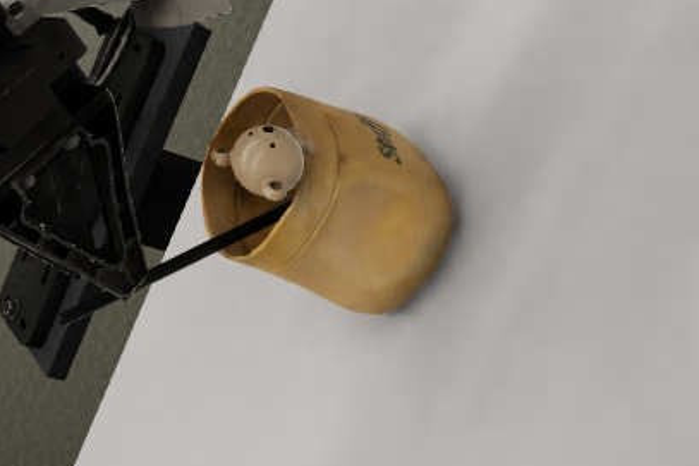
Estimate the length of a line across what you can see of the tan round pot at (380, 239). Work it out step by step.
Real size ≈ 7.6 cm
Edges: (290, 283), (362, 113)
Apparent size = √((362 − 290)² + (283 − 113)²) = 185 px
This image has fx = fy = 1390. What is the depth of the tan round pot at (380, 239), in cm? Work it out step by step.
Depth = focal length × real size ÷ apparent size = 1390 × 7.6 ÷ 185 = 57.1 cm
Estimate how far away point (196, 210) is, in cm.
75.1
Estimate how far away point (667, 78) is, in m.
0.495
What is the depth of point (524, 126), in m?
0.551
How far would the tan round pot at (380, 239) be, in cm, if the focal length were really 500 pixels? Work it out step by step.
Depth = focal length × real size ÷ apparent size = 500 × 7.6 ÷ 185 = 20.5 cm
